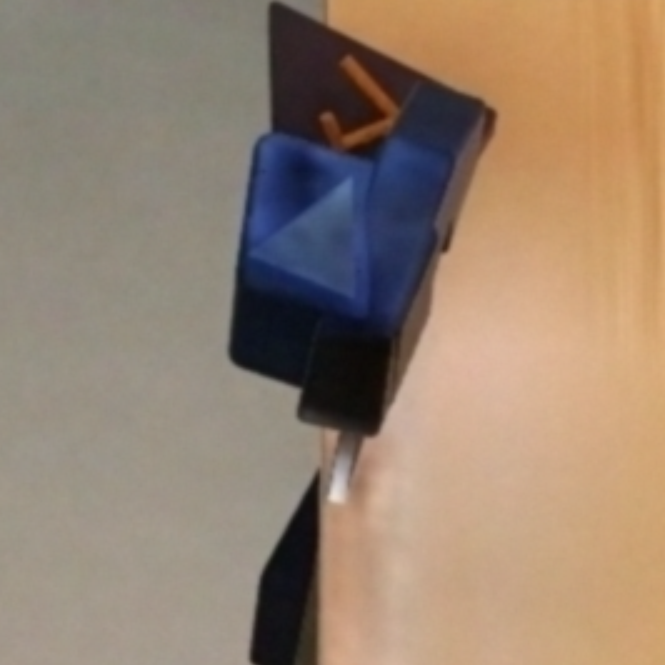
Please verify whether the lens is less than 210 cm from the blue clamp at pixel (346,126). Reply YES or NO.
YES.
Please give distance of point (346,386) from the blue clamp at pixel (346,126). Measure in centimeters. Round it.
11 cm.
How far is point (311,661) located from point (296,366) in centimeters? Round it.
10 cm.
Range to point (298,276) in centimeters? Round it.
97 cm.
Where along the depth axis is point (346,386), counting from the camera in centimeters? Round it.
97 cm.
